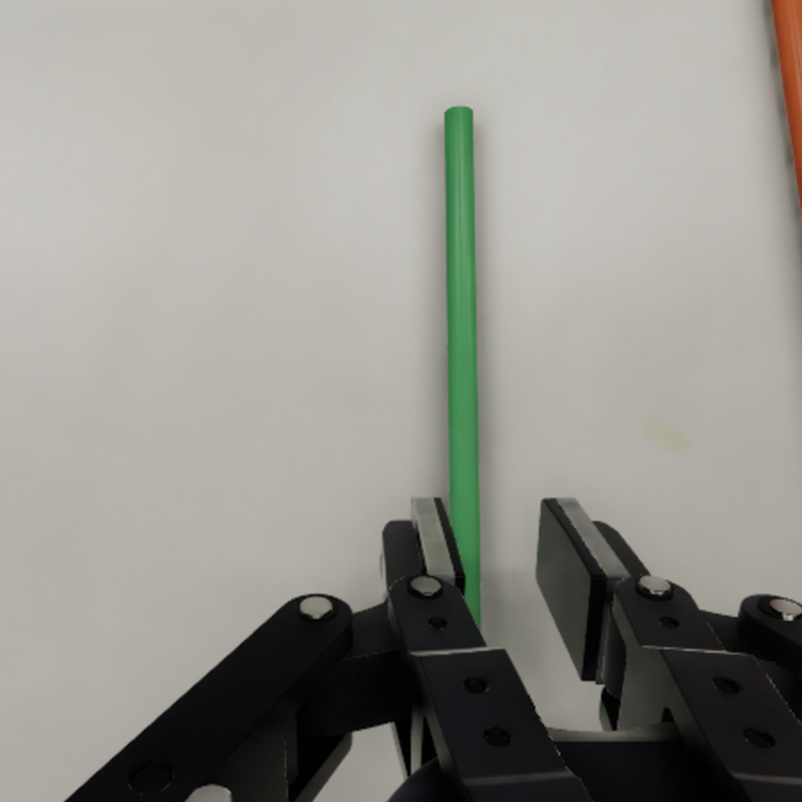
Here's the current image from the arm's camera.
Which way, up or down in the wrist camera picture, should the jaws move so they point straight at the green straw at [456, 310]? up
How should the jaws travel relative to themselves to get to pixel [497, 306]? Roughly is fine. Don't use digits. right by one centimetre; up by four centimetres; forward by five centimetres
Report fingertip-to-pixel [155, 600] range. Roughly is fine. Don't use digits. nine centimetres
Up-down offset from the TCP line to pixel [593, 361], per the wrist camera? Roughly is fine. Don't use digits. up by three centimetres
